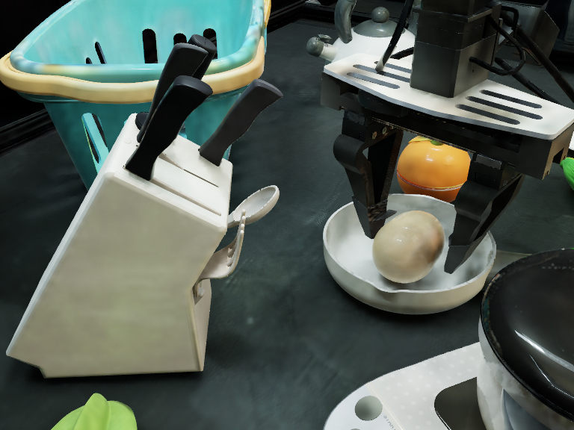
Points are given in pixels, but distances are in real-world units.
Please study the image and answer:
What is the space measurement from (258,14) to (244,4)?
0.098 m

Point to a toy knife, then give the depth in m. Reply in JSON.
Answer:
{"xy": [236, 122], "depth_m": 0.335}

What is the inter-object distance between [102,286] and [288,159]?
297mm

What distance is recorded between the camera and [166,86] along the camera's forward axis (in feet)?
0.998

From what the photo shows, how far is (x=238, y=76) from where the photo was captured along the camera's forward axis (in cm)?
42.9

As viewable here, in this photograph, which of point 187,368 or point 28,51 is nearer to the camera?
point 187,368

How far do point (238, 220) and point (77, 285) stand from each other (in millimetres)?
99

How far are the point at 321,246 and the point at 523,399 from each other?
24.5cm

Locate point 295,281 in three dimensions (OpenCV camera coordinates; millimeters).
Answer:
(6, 46, 434)

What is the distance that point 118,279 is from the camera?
319 mm

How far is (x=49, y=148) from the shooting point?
613 mm

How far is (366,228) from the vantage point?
1.428ft

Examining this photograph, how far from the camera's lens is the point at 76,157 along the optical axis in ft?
1.608

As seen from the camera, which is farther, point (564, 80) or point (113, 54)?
point (113, 54)

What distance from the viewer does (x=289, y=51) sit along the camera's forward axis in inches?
33.60

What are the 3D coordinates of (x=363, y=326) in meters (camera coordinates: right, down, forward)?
(0.048, 0.070, 0.395)

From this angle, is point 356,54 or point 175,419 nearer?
point 175,419

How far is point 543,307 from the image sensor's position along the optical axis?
0.253m
